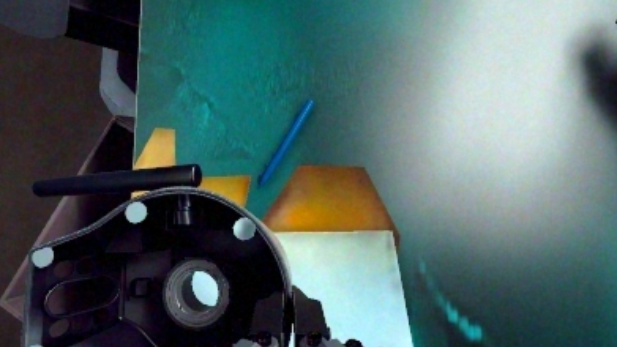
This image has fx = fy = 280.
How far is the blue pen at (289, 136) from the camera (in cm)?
29.4
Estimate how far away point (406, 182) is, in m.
0.29
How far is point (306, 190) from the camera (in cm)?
29.4
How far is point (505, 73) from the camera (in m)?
0.29
